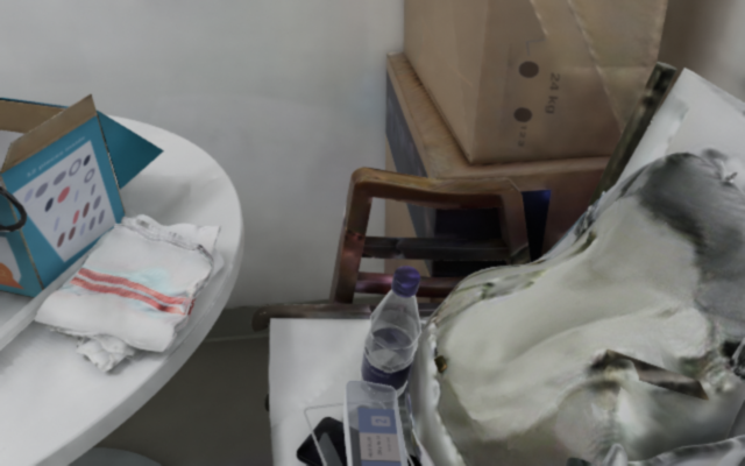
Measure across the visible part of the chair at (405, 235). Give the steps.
Real size ~ 27.0 cm
Endpoints: (339, 235), (527, 235)
Size in the image = 527 - 339 = 188 px
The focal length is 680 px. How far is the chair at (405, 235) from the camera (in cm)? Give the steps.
Distance = focal length * real size / size in the image = 680 * 27.0 / 188 = 97.7 cm
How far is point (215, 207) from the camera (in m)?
0.930
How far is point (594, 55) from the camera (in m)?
0.921
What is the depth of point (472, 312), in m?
0.736
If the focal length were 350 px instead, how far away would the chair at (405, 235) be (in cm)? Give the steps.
Distance = focal length * real size / size in the image = 350 * 27.0 / 188 = 50.3 cm
